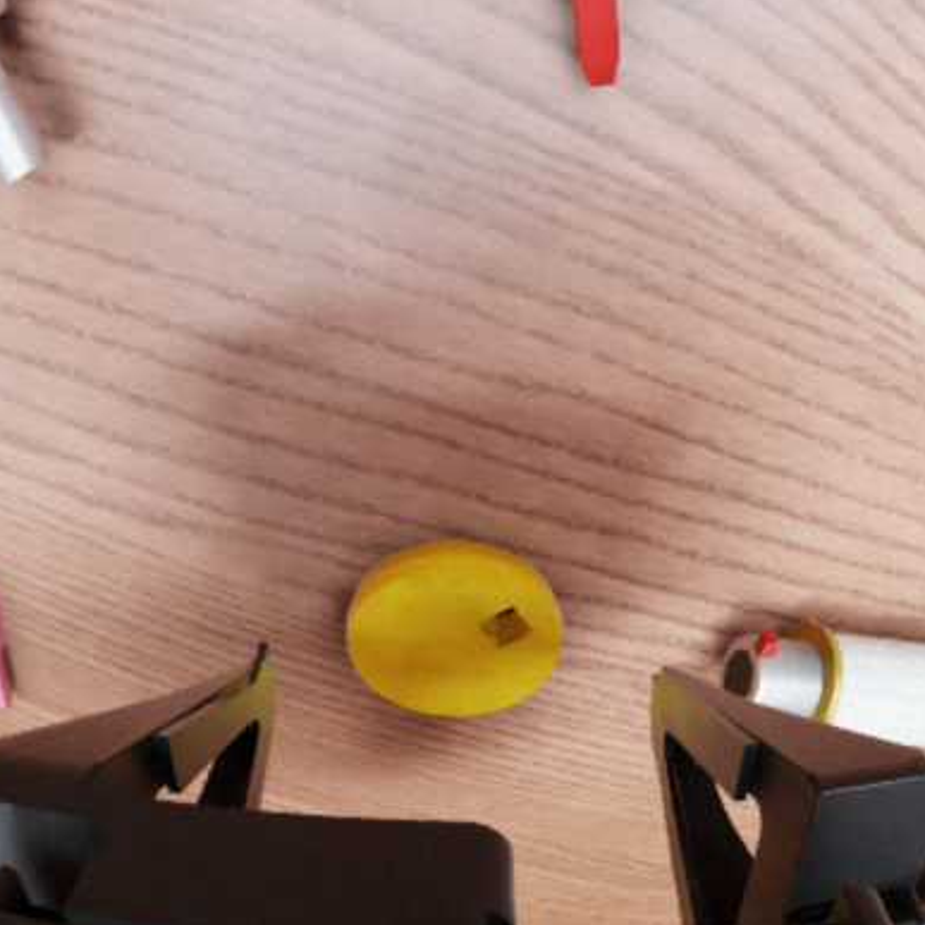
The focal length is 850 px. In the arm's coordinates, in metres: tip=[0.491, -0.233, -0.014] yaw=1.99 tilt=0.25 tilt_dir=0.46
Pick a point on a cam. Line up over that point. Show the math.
Cam: at (426, 665)
Where the gripper would land: (461, 613)
Error right in the image ≈ -0.009 m
Error up in the image ≈ -0.017 m
Image right, in the arm's axes = (cos(yaw), sin(yaw)) = (cos(1.99), sin(1.99)) = (-0.407, 0.913)
Image up, in the arm's axes = (-sin(yaw), cos(yaw)) = (-0.913, -0.407)
Move = error right × image right + error up × image up = -0.009 × (-0.407, 0.913) + (-0.017) × (-0.913, -0.407) = (0.019, -0.001) m
Goal = tip + move = (0.491, -0.233) + (0.019, -0.001) = (0.510, -0.234) m
Length of the move = √(0.019² + (-0.001)²) = 0.019 m
Already lined up (within 0.02 m)? 0.019 < 0.02, so yes
